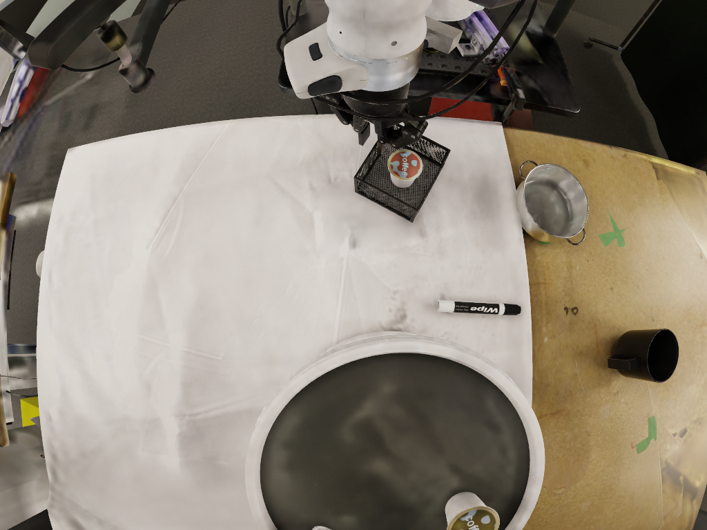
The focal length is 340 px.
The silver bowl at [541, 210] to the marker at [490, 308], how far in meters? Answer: 0.194
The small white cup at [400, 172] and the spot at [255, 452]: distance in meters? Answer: 0.394
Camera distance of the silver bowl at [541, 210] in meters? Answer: 0.503
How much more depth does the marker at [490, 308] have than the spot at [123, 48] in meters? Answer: 0.195
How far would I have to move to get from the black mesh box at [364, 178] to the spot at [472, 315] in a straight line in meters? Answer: 0.262
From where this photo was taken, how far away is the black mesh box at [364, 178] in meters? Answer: 0.515
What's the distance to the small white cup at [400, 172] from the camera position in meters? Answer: 0.471
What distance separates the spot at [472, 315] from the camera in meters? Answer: 0.480
